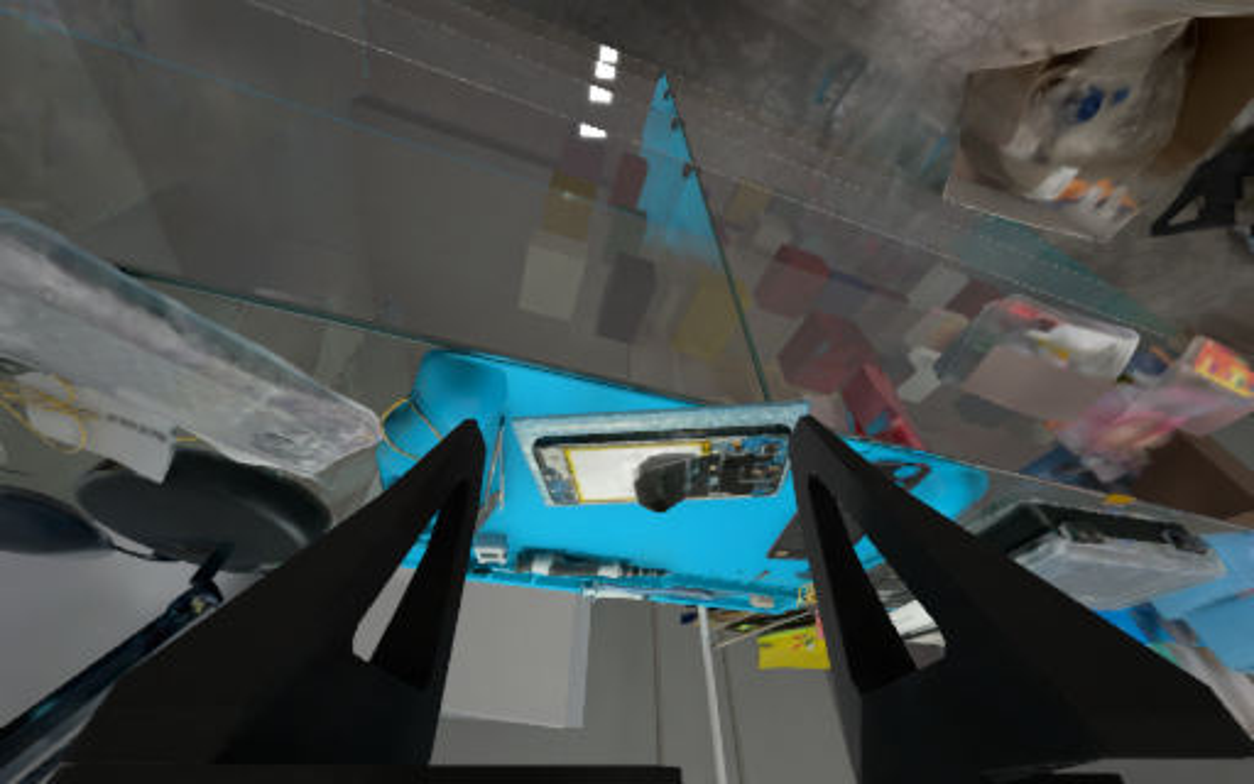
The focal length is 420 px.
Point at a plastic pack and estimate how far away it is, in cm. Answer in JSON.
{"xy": [1066, 351], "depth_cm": 51.3}
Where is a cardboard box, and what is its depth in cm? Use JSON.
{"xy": [1083, 25], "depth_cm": 99.0}
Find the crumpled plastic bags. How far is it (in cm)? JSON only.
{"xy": [1130, 121], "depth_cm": 111.2}
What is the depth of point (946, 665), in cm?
6.6
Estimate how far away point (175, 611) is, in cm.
30.4
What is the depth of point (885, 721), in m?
0.082
